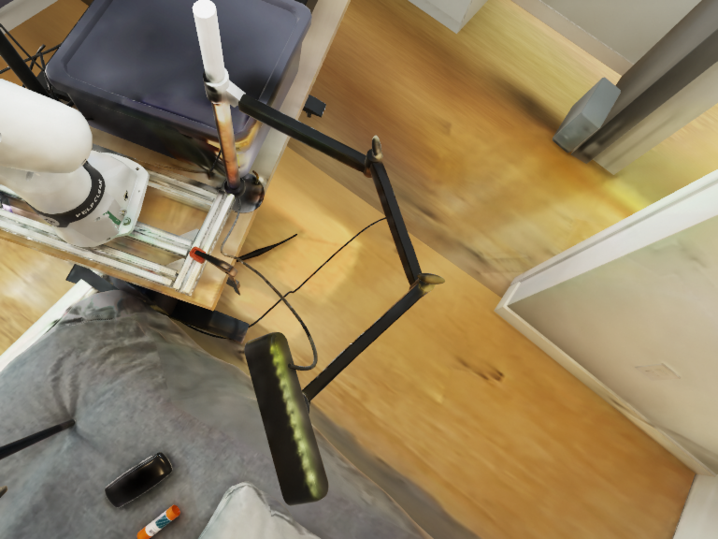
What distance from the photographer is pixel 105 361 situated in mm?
1143

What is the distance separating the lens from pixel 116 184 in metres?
0.875

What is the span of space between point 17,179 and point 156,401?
25.61 inches

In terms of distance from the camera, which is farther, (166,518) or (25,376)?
(25,376)

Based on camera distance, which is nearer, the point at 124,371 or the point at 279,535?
the point at 279,535

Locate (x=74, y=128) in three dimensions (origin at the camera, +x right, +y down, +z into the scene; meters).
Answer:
(-0.395, -0.195, 0.600)

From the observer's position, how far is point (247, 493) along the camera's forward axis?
96.4 cm

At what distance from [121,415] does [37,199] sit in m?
0.611

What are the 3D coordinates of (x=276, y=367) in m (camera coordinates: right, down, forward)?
(-0.085, 0.101, 0.445)

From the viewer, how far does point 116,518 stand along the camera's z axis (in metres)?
1.036

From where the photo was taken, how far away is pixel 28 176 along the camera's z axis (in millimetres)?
695

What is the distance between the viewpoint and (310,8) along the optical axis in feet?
4.002

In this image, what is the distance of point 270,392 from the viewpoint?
44.5cm

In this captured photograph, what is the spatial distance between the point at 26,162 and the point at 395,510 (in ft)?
3.985

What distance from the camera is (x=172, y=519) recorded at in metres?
1.015

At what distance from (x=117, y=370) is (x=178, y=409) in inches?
7.73

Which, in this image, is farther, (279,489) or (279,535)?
(279,489)

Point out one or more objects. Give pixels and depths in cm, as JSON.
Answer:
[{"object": "black case", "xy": [113, 491], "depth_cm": 102.1}, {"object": "small glue stick", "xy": [157, 522], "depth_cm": 101.1}]
